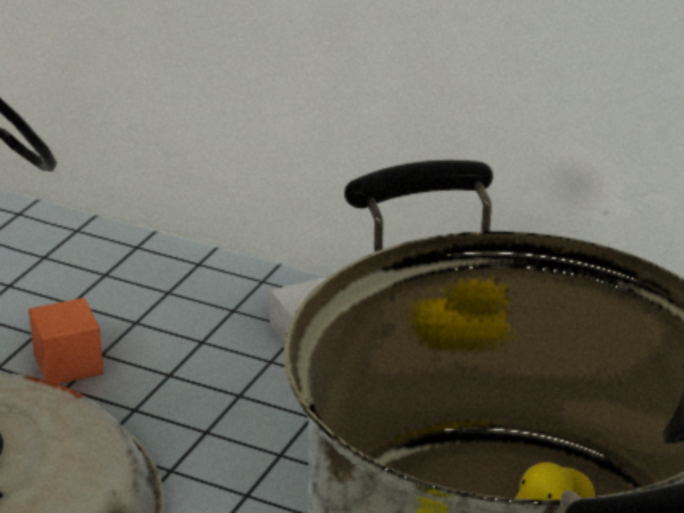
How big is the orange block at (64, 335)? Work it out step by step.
True size ~ 4.7 cm
Edges: (58, 301), (74, 380)
Apparent size = sqrt((74 - 58)**2 + (380 - 301)**2) = 81 px
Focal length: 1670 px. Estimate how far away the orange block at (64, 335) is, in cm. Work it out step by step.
Depth = focal length * true size / apparent size = 1670 * 4.7 / 81 = 96.9 cm
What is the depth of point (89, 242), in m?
1.09
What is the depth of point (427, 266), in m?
0.86
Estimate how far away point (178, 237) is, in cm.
109.8
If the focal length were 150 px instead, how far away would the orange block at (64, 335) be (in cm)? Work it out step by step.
Depth = focal length * true size / apparent size = 150 * 4.7 / 81 = 8.7 cm
